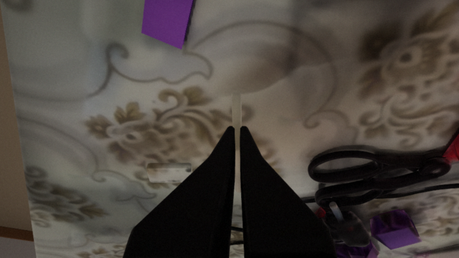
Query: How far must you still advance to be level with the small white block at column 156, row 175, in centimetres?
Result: 7.2 cm
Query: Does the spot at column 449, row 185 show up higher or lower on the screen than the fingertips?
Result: lower
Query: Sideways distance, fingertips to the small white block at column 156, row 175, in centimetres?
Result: 8.0 cm to the left
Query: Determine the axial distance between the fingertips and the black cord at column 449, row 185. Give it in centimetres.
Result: 6.9 cm
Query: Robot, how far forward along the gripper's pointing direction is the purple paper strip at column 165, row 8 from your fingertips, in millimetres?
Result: 61 mm
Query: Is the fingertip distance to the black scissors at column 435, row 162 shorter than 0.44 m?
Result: yes
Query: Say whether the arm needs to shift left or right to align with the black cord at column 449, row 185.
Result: right
